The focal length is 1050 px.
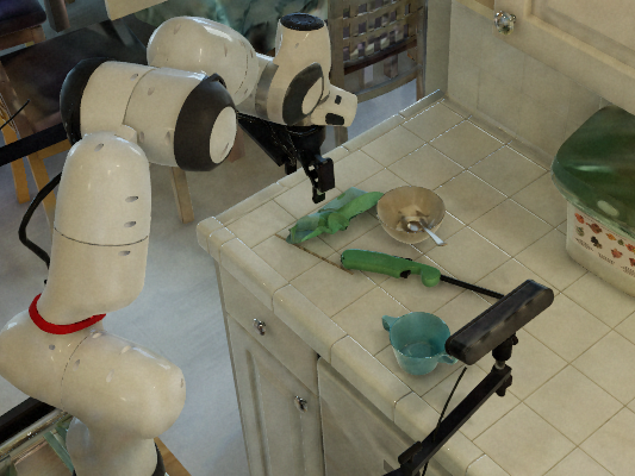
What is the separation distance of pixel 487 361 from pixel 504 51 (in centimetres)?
63.9

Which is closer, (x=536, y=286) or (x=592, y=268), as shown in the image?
(x=536, y=286)

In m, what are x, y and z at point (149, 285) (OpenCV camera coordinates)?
(-0.501, 0.140, 3.121)

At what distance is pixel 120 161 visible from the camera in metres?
1.16

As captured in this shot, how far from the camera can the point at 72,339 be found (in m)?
1.25

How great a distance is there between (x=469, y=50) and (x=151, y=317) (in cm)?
136.9

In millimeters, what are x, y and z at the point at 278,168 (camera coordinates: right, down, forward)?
(-131, -231, 3473)

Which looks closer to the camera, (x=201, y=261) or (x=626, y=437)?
(x=626, y=437)

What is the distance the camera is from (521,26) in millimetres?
1471

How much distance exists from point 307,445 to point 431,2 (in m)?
0.92

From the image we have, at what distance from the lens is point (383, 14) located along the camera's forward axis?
3.00 metres

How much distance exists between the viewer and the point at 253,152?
3.54 meters

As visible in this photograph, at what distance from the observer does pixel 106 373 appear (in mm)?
1226

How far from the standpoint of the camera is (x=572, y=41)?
141.1 cm

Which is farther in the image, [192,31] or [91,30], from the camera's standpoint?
[91,30]

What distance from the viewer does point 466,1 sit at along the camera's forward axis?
5.169ft

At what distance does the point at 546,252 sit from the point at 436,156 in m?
0.33
